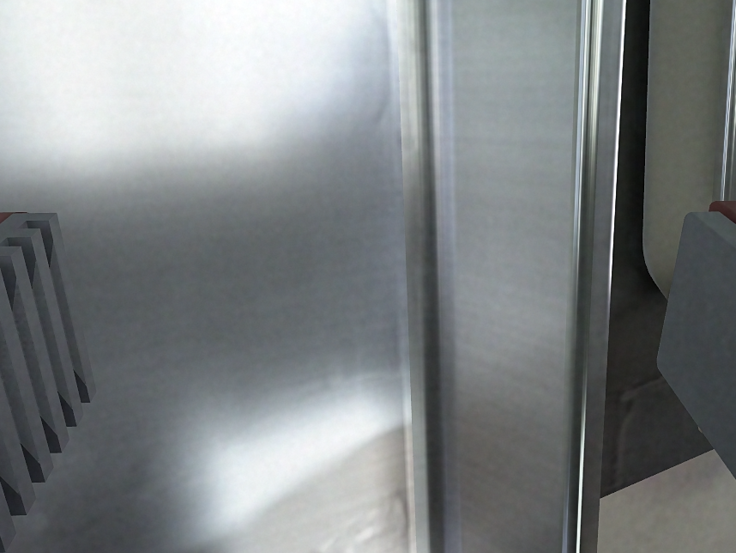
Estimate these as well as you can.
Does the spot at (x=166, y=386) lie beyond 20 inches of the camera? Reply YES or NO.
NO.
Depth-wise, how much farther is the spot at (x=431, y=94) than the spot at (x=66, y=298)? Use inches. No need to be exact.
Roughly 7 inches.
The spot at (x=42, y=319) vs the spot at (x=477, y=80): is the first one farther from the camera? Reply YES or NO.
NO.
How far apart are the spot at (x=477, y=80) and the spot at (x=412, y=220) in real space, point to point? Use inches. No need to be exact.
Roughly 2 inches.
Estimate the distance that separates the spot at (x=431, y=94) and the spot at (x=42, y=319). Use inches. No need to be exact.
Roughly 8 inches.
Estimate the camera's range to the spot at (x=497, y=21). Use inches. No need to be exact.
Roughly 8 inches.
